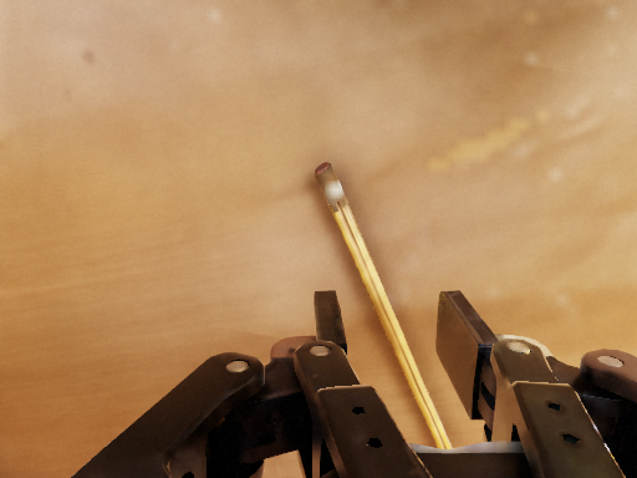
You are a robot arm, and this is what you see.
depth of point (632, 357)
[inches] 5 inches.
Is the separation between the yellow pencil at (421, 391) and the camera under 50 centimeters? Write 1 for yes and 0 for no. 1
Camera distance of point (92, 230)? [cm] 21 centimeters.
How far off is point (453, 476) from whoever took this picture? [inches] 3 inches.
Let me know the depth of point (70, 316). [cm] 23 centimeters.
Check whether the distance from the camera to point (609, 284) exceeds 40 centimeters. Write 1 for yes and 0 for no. 0
